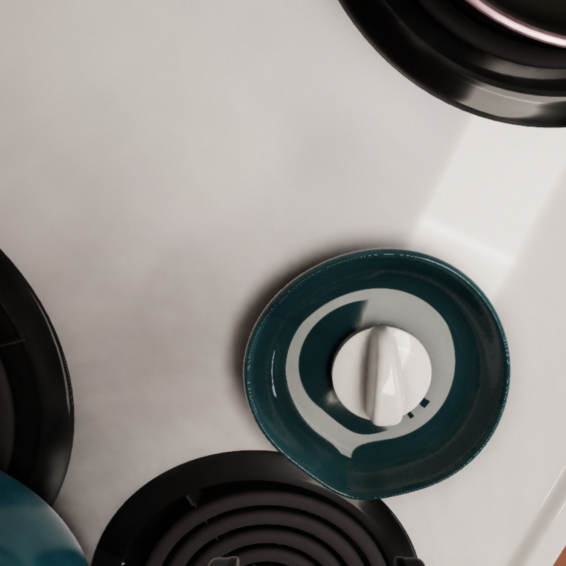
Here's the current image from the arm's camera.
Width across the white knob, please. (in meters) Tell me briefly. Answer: I'd estimate 0.050 m.
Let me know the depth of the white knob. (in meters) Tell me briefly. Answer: 0.229 m from the camera.
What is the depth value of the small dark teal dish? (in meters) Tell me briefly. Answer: 0.234 m.
